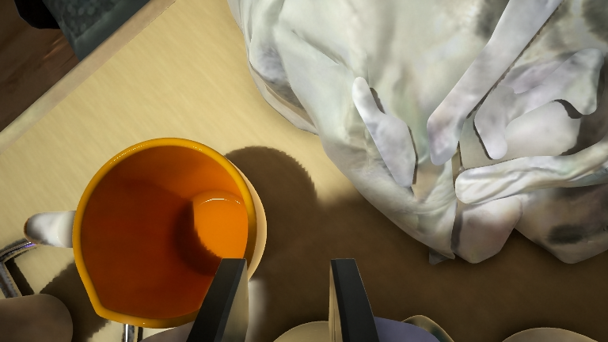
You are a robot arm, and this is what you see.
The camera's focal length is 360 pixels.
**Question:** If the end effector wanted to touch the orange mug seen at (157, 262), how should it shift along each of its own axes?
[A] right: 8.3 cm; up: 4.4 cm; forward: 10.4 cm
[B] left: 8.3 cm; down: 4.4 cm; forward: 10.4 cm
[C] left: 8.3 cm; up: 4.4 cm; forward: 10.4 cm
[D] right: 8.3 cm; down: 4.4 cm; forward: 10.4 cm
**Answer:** B

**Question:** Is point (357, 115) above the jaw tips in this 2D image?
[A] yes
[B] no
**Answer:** A

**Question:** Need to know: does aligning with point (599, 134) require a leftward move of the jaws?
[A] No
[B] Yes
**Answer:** A

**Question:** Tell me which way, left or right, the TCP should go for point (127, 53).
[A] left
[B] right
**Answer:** A

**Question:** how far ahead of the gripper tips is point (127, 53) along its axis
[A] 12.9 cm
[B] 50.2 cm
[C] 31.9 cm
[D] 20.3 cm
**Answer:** D

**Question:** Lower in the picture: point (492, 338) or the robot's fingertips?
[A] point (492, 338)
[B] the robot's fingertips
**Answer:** A

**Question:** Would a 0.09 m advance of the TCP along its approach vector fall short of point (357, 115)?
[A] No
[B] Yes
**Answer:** A

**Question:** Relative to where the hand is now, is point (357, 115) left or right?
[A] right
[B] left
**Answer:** A

